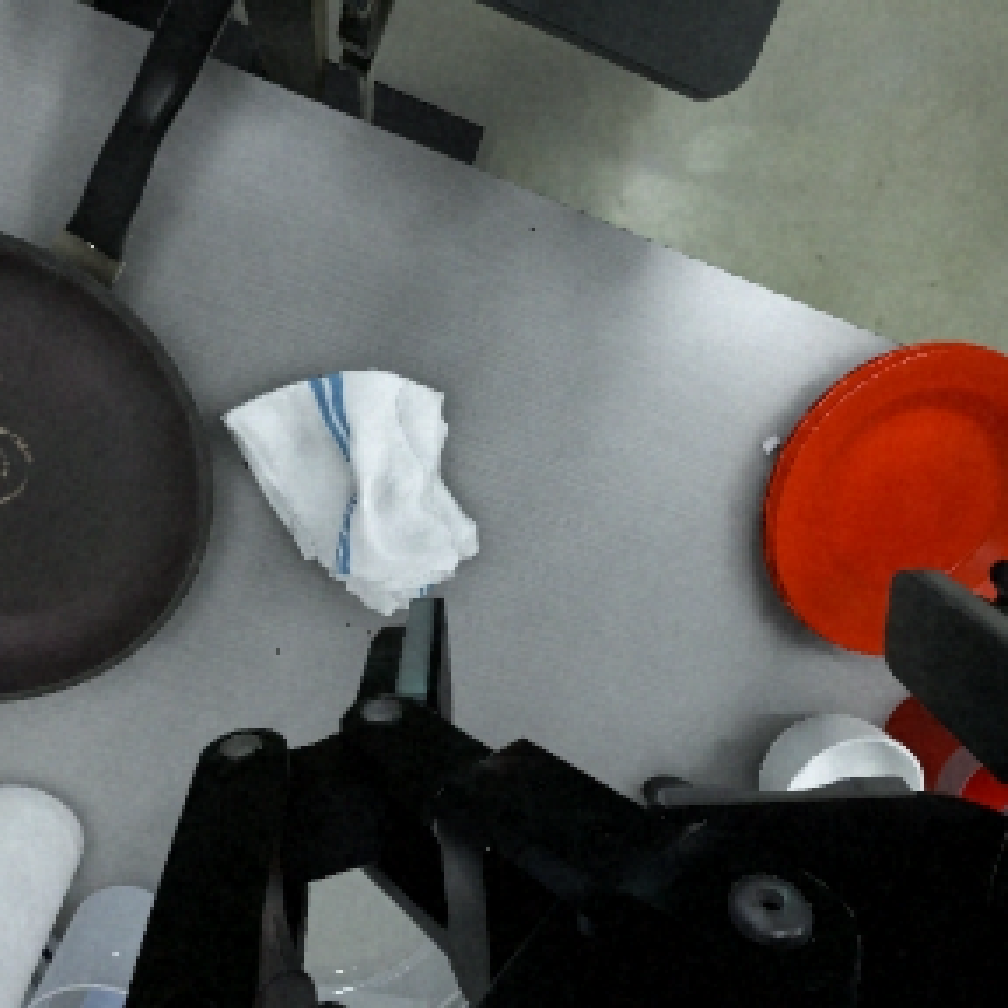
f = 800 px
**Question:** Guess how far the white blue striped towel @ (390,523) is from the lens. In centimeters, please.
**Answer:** 52.3cm

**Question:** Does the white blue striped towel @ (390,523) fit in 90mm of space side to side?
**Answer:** no

